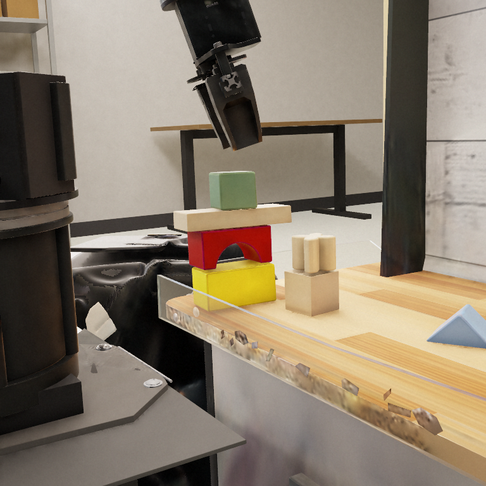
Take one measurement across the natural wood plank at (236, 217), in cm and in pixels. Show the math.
Real size ≈ 9.3 cm
Endpoints: (174, 222), (291, 213)
Size in pixels = √((291 − 174)² + (222 − 213)²) = 117 px
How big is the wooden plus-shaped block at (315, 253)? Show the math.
Real size ≈ 3.2 cm
Endpoints: (292, 253), (336, 253)
Size in pixels = 336 − 292 = 44 px
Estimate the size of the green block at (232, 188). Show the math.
Real size ≈ 2.9 cm
Endpoints: (231, 171), (234, 209)
Size in pixels = √((234 − 231)² + (209 − 171)²) = 38 px
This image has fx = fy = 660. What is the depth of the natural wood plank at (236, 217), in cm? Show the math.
Distance = focal length × real size ÷ size in pixels = 660 × 9.3 ÷ 117 = 52.5 cm
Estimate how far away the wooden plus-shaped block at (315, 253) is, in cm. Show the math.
Distance = focal length × real size ÷ size in pixels = 660 × 3.2 ÷ 44 = 48.0 cm
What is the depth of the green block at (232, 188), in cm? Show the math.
Distance = focal length × real size ÷ size in pixels = 660 × 2.9 ÷ 38 = 50.4 cm
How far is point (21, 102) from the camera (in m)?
0.243
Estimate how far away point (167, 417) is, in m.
0.280
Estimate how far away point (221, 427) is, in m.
0.269
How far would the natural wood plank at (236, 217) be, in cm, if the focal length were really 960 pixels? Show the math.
Distance = focal length × real size ÷ size in pixels = 960 × 9.3 ÷ 117 = 76.3 cm
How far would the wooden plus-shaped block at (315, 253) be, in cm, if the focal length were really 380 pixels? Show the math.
Distance = focal length × real size ÷ size in pixels = 380 × 3.2 ÷ 44 = 27.6 cm
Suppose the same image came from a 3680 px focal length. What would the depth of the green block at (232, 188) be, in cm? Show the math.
Distance = focal length × real size ÷ size in pixels = 3680 × 2.9 ÷ 38 = 280.8 cm
